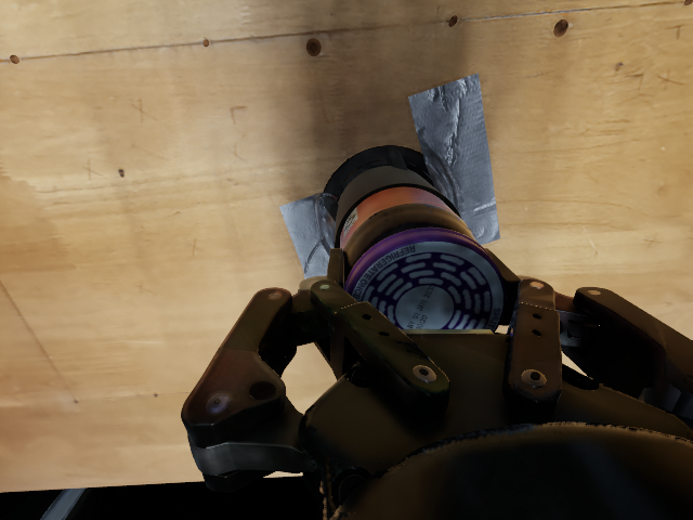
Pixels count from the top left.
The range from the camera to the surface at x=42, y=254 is 0.266 m.
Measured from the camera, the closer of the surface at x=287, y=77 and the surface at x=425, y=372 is the surface at x=425, y=372.
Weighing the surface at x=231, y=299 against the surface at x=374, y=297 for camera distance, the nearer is the surface at x=374, y=297.
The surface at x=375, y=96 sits 0.219 m from the camera.
